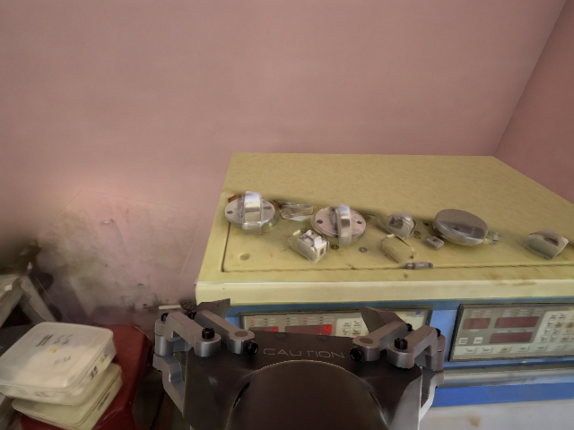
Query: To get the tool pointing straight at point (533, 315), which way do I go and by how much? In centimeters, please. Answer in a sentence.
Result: 33.9 cm right and 7.1 cm down should do it.
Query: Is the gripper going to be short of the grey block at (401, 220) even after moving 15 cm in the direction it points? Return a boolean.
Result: true
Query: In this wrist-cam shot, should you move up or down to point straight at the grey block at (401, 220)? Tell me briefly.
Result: In the picture, up.
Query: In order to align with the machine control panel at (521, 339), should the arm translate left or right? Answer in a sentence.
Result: For the machine control panel at (521, 339), it's right.
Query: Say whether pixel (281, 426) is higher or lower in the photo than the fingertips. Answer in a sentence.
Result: Pixel (281, 426) is lower in the photo.
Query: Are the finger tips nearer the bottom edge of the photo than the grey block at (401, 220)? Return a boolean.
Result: True.
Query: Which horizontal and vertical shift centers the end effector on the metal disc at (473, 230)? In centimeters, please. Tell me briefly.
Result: Approximately 26.1 cm right and 4.9 cm up.
